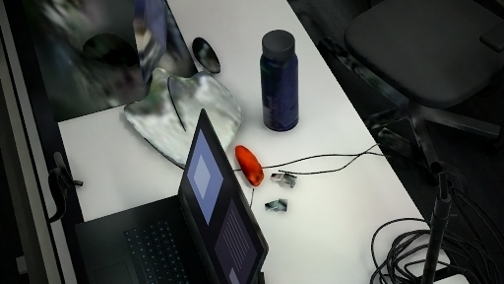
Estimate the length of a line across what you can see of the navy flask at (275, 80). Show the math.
Physical size ≈ 9.0 cm
Edge pixels: (261, 81), (298, 80)
Size in pixels = √((298 − 261)² + (81 − 80)²) = 37 px
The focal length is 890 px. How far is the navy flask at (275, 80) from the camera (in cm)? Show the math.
Distance from the camera = focal length × physical size ÷ size in pixels = 890 × 9.0 ÷ 37 = 216.5 cm
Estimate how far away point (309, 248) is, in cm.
200.7
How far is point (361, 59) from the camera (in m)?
2.879
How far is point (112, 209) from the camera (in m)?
2.104
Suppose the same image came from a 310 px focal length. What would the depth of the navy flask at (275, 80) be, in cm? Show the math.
Distance from the camera = focal length × physical size ÷ size in pixels = 310 × 9.0 ÷ 37 = 75.4 cm
